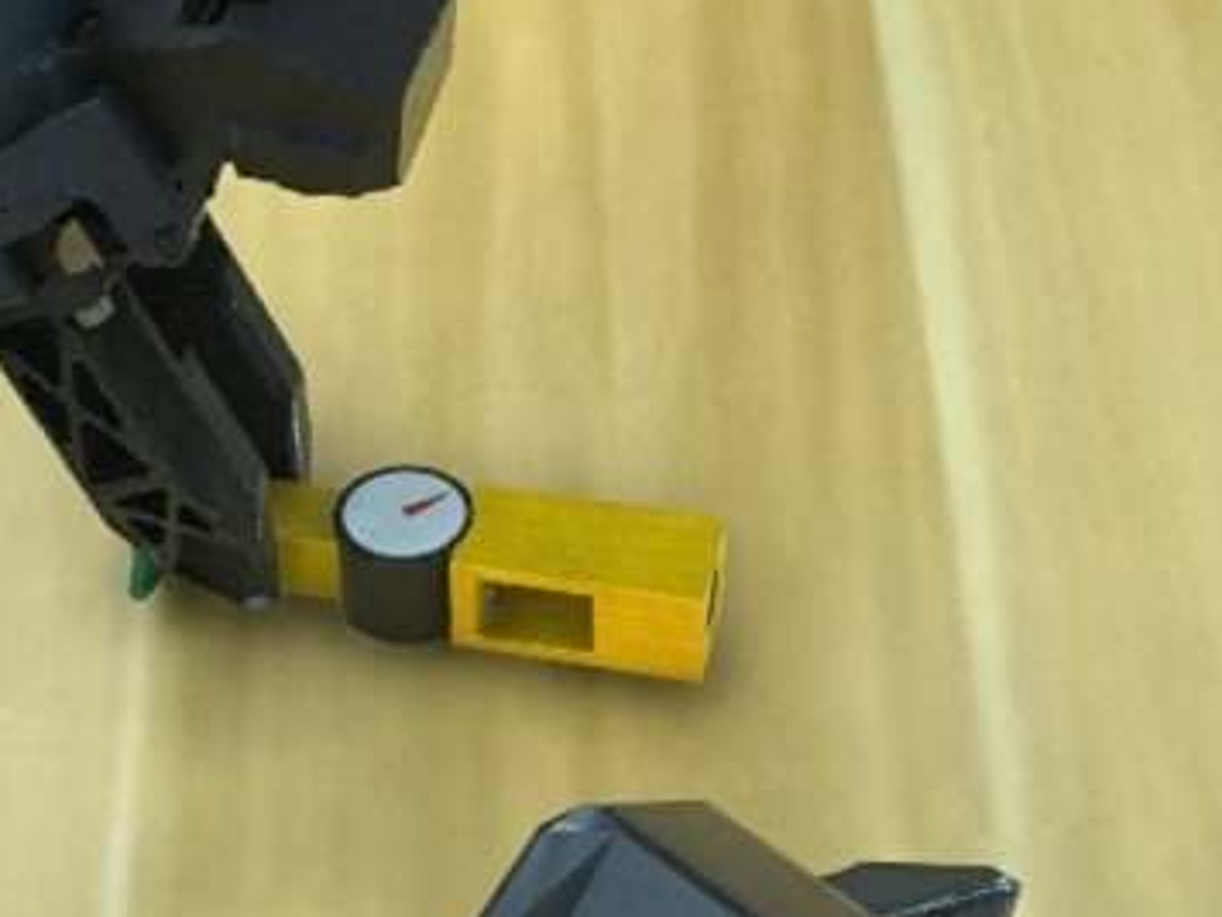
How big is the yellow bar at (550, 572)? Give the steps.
Real span: about 7.4 cm
Endpoints: (274, 538), (720, 594)
Span in pixels = sqrt((720 - 274)^2 + (594 - 538)^2) = 450 px
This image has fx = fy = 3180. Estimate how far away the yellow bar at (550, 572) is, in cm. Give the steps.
Depth = focal length * real span / span in pixels = 3180 * 7.4 / 450 = 52.3 cm
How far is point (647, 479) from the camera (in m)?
0.564
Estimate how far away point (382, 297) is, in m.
0.597
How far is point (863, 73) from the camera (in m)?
0.651
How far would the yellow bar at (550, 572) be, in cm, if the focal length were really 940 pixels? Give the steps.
Depth = focal length * real span / span in pixels = 940 * 7.4 / 450 = 15.5 cm
